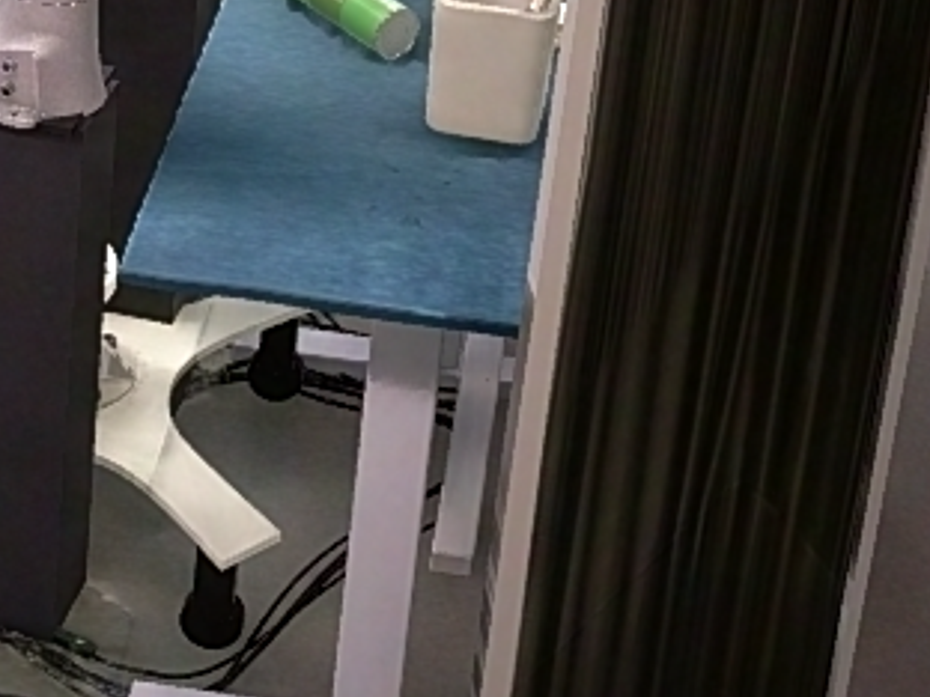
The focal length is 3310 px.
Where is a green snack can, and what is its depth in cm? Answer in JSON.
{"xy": [365, 16], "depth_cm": 400.0}
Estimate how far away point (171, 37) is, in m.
4.275
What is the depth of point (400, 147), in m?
3.805
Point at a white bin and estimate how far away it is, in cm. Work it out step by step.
Pixel: (493, 81)
Endpoints: (435, 11), (556, 31)
Size in the image = sqrt((556 - 435)^2 + (31 - 11)^2) = 123 px
Actual size ≈ 14.0 cm
Distance from the camera = focal length * actual size / size in the image = 3310 * 14.0 / 123 = 376.7 cm
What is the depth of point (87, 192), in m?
3.852
